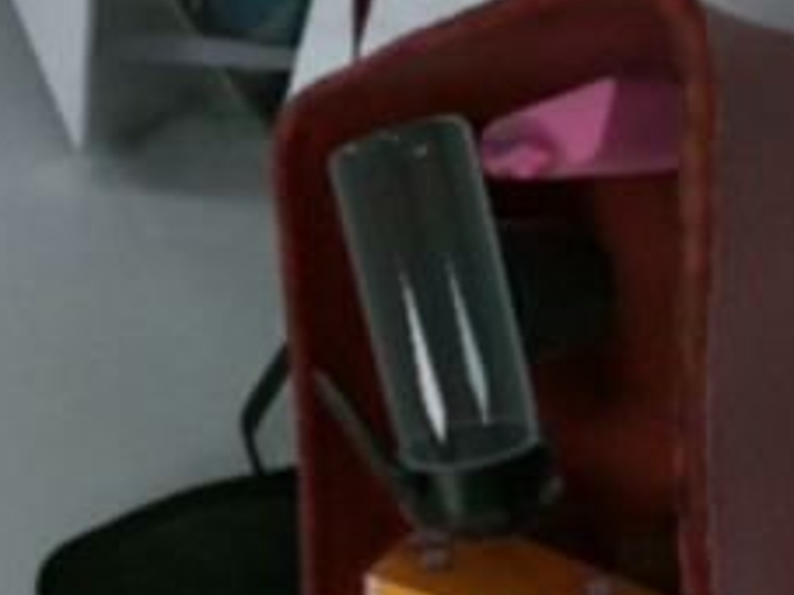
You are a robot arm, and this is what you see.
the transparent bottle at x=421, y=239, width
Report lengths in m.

around 0.070 m

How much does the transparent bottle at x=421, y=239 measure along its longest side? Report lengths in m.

around 0.167 m

